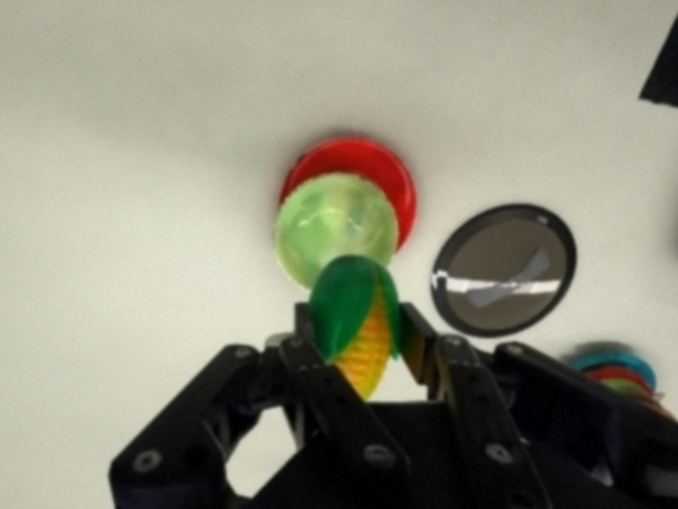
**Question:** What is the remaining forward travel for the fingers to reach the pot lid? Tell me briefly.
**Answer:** Approx. 105 millimetres.

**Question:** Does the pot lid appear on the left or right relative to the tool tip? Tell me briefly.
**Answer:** Hmm, right.

